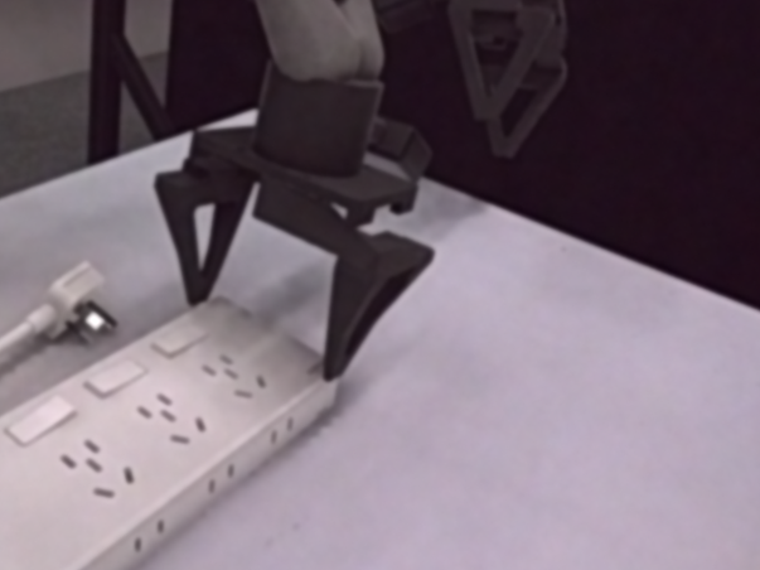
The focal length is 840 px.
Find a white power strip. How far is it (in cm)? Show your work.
Location: (203, 419)
Edge pixels: (43, 392), (139, 563)
Apparent size = √((139 − 43)² + (563 − 392)²) = 196 px
Real size ≈ 9.0 cm
Depth = focal length × real size / apparent size = 840 × 9.0 / 196 = 38.6 cm
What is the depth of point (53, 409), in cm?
37.9
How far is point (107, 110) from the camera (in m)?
1.89
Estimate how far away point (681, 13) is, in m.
1.48
